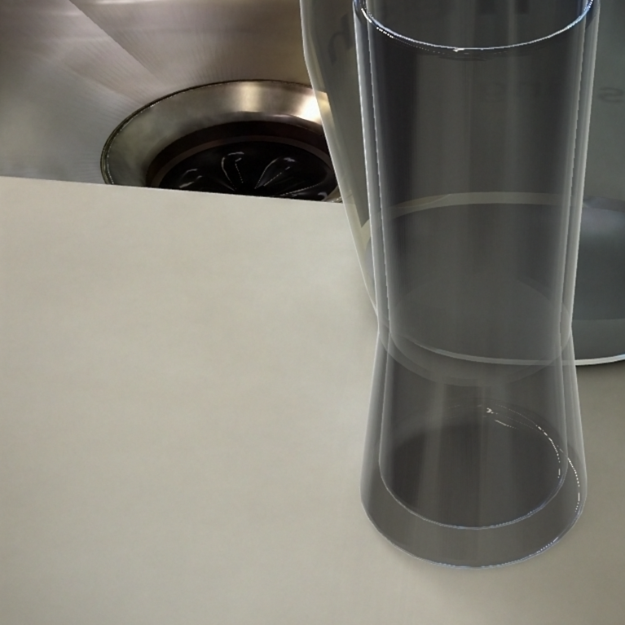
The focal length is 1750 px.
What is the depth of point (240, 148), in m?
0.788
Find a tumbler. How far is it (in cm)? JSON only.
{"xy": [515, 153], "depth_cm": 26.8}
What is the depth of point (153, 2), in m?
0.852
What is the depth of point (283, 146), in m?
0.788
